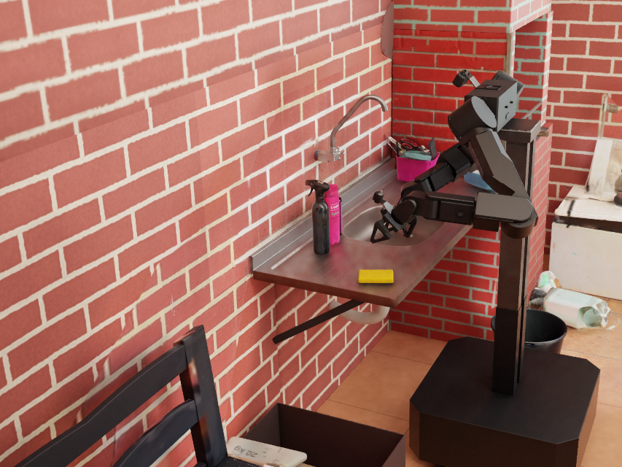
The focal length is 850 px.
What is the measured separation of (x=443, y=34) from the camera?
3.500m

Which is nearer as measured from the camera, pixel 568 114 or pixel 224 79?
pixel 224 79

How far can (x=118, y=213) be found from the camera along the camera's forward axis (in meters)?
2.195

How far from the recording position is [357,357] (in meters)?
3.828

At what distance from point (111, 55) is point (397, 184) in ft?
5.808

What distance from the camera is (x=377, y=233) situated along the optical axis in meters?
3.394

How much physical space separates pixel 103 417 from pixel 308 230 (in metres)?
1.282

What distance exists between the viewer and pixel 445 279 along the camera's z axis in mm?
3887

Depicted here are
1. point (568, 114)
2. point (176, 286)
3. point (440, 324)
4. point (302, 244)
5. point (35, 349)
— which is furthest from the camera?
point (568, 114)

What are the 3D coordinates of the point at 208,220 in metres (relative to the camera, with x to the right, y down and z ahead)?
(-0.313, -0.041, 2.573)

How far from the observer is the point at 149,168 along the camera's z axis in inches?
89.87

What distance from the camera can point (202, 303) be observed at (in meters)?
2.616

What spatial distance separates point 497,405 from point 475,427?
0.154 meters

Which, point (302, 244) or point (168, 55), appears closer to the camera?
point (168, 55)

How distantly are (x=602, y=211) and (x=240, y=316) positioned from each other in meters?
2.260

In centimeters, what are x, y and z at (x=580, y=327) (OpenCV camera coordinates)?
(128.4, 44.9, 404.6)

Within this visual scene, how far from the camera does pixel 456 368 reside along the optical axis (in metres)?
3.326

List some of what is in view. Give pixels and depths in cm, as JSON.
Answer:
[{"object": "tap spout", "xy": [337, 127], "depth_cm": 306.1}, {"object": "white jug", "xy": [593, 308], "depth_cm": 400.8}, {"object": "black spray bottle", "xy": [319, 218], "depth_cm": 288.9}]
